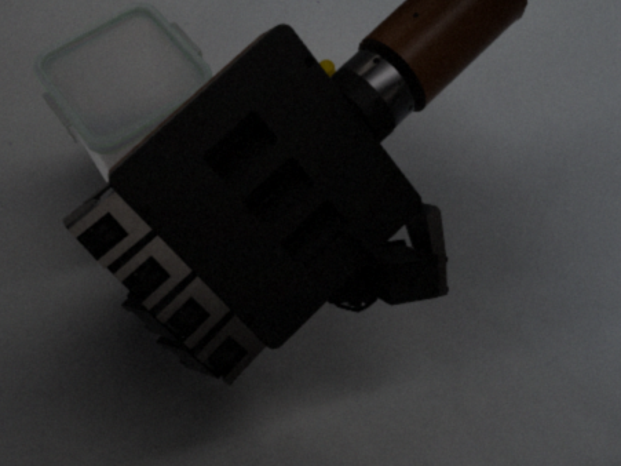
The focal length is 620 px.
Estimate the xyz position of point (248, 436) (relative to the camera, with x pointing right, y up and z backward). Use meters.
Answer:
(-0.050, -0.162, -0.490)

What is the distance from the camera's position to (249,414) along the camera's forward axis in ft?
1.633

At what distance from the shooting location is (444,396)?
1.669 feet

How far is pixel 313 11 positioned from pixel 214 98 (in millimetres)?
438

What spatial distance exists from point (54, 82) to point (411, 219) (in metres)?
0.261

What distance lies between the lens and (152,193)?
293mm

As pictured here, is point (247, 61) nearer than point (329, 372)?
Yes

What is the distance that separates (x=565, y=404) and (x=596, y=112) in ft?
1.004

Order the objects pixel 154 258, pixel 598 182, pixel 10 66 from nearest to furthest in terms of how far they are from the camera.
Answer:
pixel 154 258 → pixel 598 182 → pixel 10 66

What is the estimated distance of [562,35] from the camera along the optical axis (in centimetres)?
68.5

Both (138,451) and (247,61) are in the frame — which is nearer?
(247,61)

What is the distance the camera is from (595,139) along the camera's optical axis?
0.624m

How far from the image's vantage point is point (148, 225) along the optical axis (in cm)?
29.3

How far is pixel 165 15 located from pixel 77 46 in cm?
27.4

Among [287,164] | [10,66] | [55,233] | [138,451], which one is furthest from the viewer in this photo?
[10,66]

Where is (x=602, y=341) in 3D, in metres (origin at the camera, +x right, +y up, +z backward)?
(0.249, -0.092, -0.533)

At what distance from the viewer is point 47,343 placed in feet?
1.700

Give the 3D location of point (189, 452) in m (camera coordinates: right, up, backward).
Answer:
(-0.096, -0.173, -0.484)

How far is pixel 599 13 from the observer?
700 mm

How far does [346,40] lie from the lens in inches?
26.53

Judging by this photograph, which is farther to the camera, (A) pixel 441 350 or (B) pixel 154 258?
(A) pixel 441 350

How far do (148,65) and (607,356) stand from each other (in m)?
0.438

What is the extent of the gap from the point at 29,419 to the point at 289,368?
8.41 inches
